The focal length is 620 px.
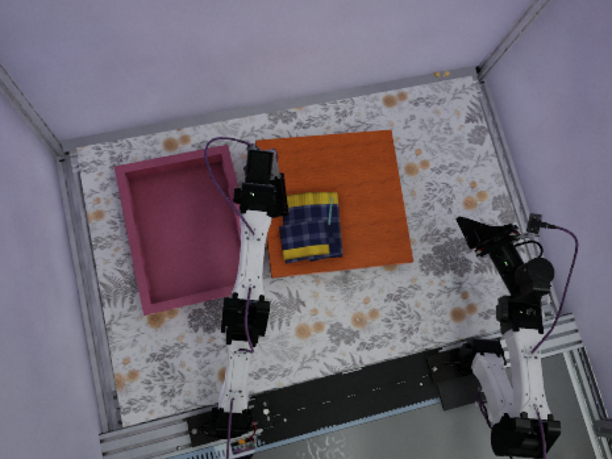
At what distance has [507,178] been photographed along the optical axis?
68.09 inches

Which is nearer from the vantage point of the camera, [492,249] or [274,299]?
[492,249]

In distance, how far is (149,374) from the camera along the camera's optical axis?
4.870 ft

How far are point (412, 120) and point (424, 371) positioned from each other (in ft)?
2.24

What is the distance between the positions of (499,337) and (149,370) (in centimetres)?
89.7

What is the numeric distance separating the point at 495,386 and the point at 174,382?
0.74m

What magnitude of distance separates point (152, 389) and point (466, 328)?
0.81 metres

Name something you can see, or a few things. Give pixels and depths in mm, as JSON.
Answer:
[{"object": "board", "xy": [370, 212], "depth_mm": 1568}, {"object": "plaid cloth", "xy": [306, 218], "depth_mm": 1520}]

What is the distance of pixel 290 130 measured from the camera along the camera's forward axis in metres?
1.67

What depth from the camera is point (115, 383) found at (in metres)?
1.49

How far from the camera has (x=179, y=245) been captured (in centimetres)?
155.8

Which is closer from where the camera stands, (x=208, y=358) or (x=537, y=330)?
(x=537, y=330)

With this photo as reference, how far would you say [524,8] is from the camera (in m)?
1.52

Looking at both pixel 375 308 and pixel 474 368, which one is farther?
pixel 375 308

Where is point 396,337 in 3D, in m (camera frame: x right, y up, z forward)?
(0.232, -0.276, 1.578)

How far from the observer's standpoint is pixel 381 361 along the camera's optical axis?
1.57m

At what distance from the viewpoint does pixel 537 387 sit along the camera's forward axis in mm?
1211

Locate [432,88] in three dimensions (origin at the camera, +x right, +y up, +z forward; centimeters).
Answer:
(35.8, 39.9, 174.9)
